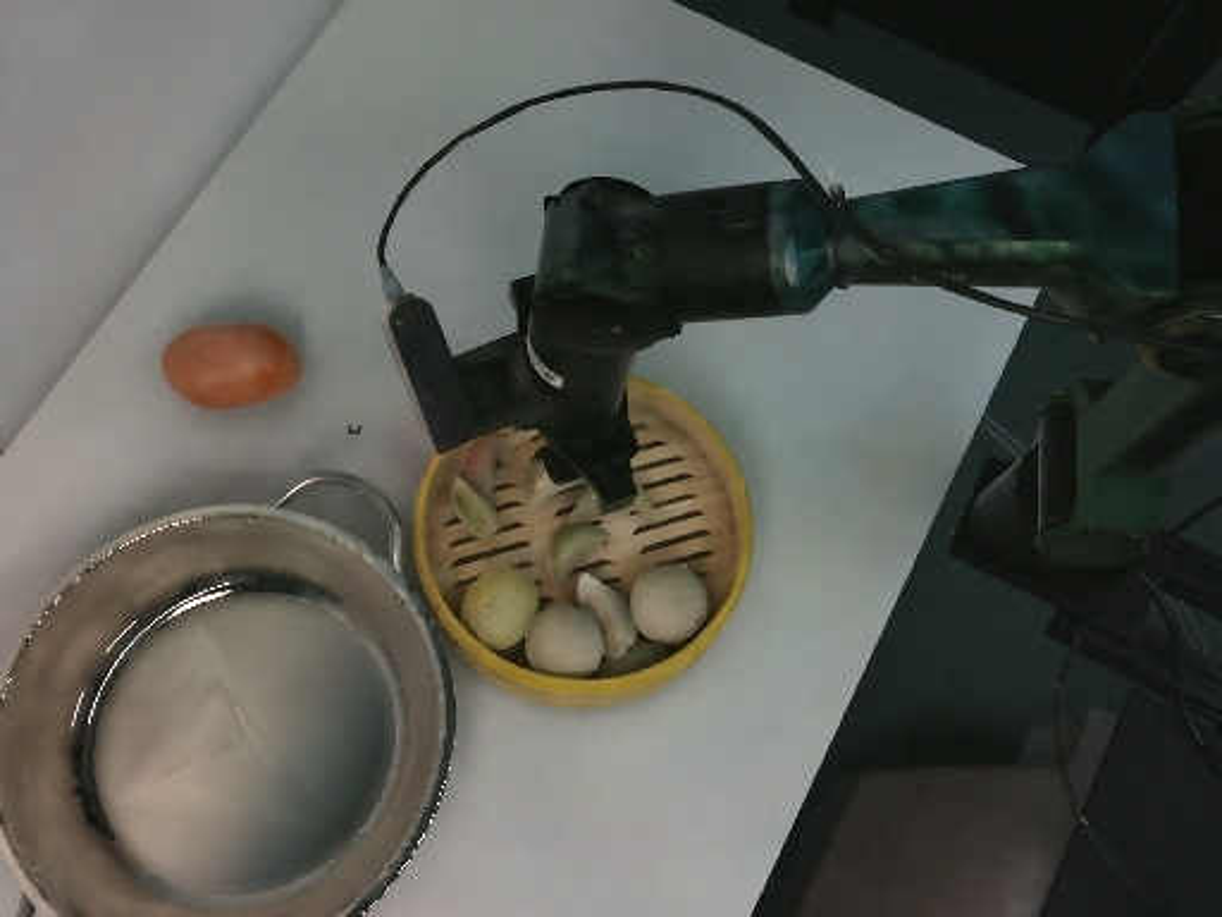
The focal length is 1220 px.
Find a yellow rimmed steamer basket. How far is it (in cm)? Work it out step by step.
Pixel: (676, 428)
Opposite edges: (434, 615), (746, 493)
Apparent span = sqrt((746 - 434)**2 + (615 - 493)**2) = 335 px
Real span ~ 21.9 cm
Distance = focal length * real span / apparent span = 1220 * 21.9 / 335 = 79.8 cm
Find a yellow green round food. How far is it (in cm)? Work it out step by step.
Pixel: (492, 614)
Opposite edges: (475, 580), (527, 632)
Apparent span = sqrt((527 - 475)**2 + (632 - 580)**2) = 74 px
Real span ~ 4.8 cm
Distance = focal length * real span / apparent span = 1220 * 4.8 / 74 = 79.1 cm
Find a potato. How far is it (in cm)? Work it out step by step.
Pixel: (213, 373)
Opposite edges: (162, 366), (303, 366)
Apparent span = 303 - 162 = 141 px
Real span ~ 9.3 cm
Distance = focal length * real span / apparent span = 1220 * 9.3 / 141 = 80.5 cm
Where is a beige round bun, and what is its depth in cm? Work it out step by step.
Pixel: (671, 602)
Opposite edges: (641, 632), (696, 576)
Apparent span = sqrt((696 - 641)**2 + (632 - 576)**2) = 78 px
Real span ~ 5.1 cm
Distance = focal length * real span / apparent span = 1220 * 5.1 / 78 = 79.8 cm
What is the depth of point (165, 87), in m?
0.833
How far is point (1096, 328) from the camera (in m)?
0.445
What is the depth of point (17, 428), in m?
0.865
